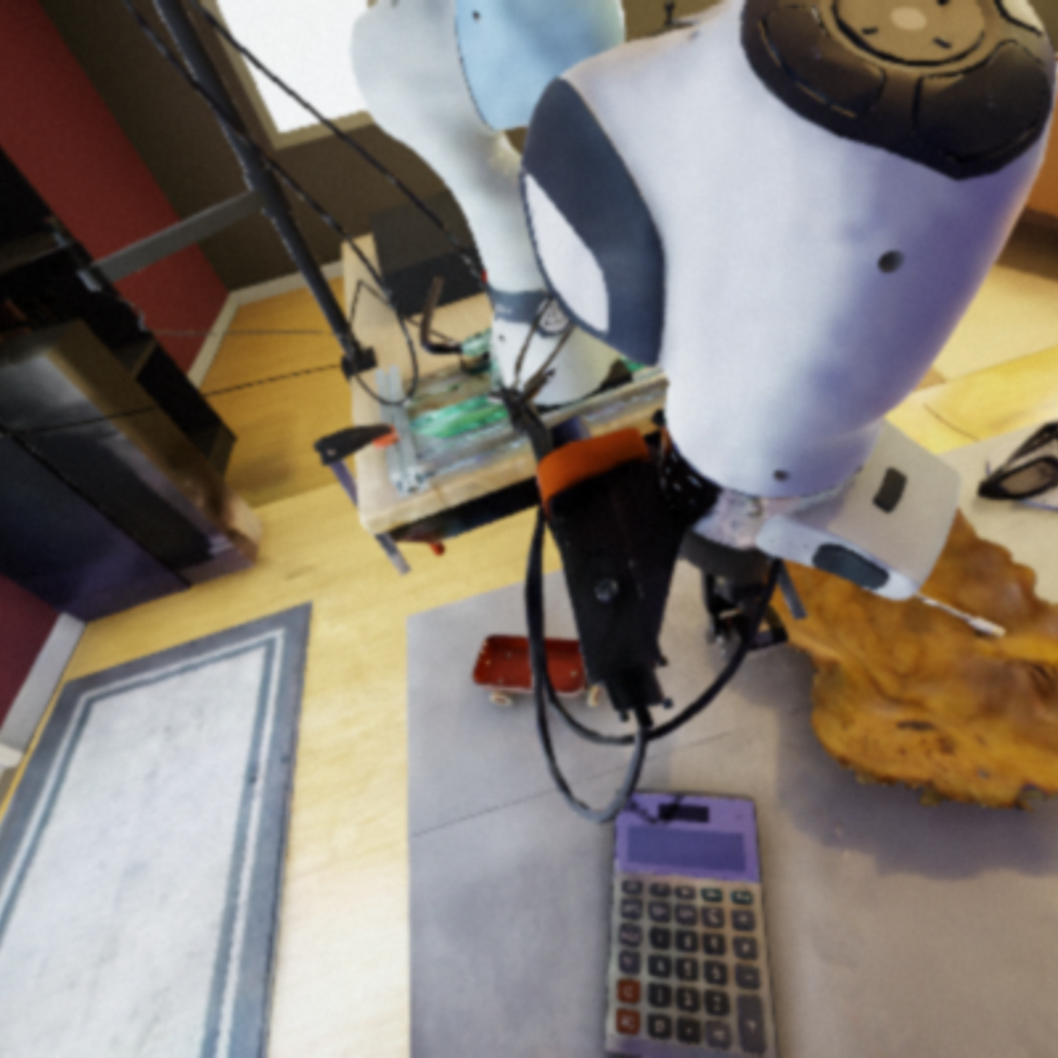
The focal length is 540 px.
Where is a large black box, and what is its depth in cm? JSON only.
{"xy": [167, 517], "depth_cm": 161.4}
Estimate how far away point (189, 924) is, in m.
1.101
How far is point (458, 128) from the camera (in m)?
0.496
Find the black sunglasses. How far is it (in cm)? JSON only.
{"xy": [1014, 480], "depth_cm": 52.1}
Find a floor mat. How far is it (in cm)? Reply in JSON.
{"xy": [43, 945], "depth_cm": 112.3}
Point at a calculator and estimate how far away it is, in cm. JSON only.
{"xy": [718, 1001], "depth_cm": 31.9}
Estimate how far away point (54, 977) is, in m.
1.079
